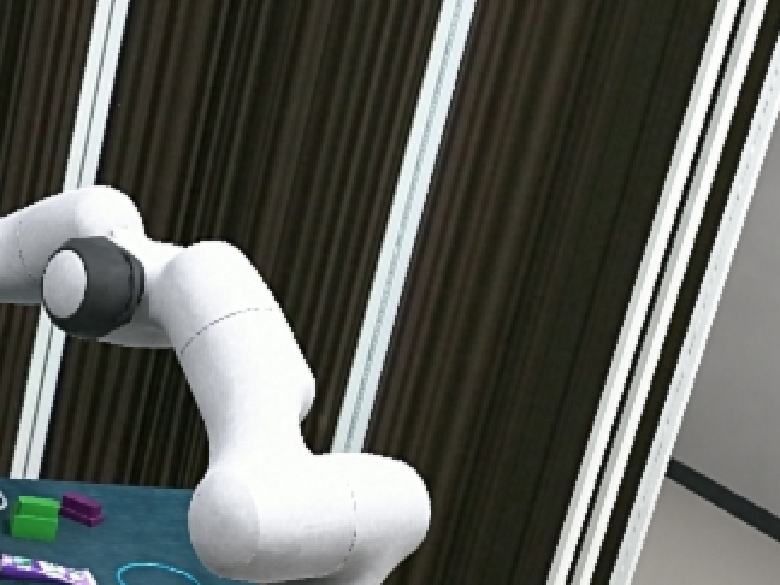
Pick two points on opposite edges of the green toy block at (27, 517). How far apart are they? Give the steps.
Physical span: about 6.5 cm
Edges: (10, 515), (57, 521)
Apparent span = sqrt((57 - 10)^2 + (521 - 515)^2) = 47 px
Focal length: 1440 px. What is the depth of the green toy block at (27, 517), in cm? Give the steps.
Depth = focal length * physical span / apparent span = 1440 * 6.5 / 47 = 199.1 cm
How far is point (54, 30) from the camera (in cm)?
237.1
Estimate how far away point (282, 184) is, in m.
2.439
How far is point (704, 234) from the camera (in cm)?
248.7
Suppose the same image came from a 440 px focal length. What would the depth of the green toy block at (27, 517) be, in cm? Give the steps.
Depth = focal length * physical span / apparent span = 440 * 6.5 / 47 = 60.9 cm
